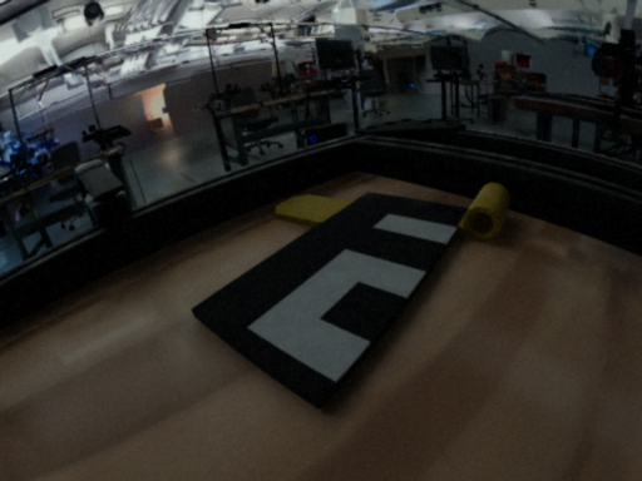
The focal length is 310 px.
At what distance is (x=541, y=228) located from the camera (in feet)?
0.337

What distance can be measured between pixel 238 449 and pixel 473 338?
59 mm

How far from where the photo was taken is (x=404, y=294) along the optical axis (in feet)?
0.255

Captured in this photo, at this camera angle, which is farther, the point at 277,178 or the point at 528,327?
the point at 277,178

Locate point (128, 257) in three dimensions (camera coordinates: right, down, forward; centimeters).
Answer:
(-9.0, 0.8, 12.4)

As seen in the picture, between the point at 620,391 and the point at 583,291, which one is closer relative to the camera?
the point at 620,391

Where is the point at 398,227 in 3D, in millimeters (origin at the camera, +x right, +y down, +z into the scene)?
(29, -5, 111)

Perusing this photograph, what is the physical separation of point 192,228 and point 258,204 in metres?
0.038

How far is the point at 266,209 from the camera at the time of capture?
158mm

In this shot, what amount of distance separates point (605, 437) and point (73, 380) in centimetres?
13.7

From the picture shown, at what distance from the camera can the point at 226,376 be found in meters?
0.067

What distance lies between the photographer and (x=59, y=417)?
0.171 ft

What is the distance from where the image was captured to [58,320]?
0.092 m

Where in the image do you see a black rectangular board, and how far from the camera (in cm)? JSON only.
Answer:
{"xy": [365, 247], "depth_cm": 10.2}

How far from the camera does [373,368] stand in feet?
0.211

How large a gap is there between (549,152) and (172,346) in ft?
0.656

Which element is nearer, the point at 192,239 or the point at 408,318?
the point at 408,318

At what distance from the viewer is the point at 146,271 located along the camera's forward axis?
11.8cm
